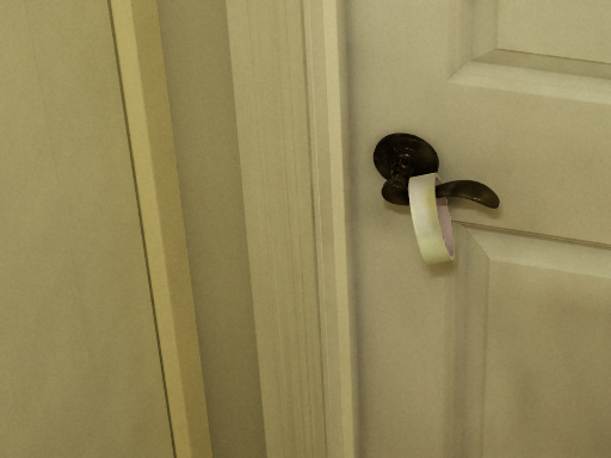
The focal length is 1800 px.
hey which is further back, the spot at pixel (22, 137) or the spot at pixel (154, 209)
=> The spot at pixel (154, 209).
For the log: distance between the spot at pixel (376, 19) and the spot at pixel (382, 218)?
=> About 25 cm.
Estimate depth: the spot at pixel (538, 50).
=> About 162 cm.
Compute the depth of the spot at pixel (382, 218) in camera coordinates.
=> About 182 cm.
Compute the depth of the spot at pixel (93, 302) in camera coordinates.
=> About 162 cm.
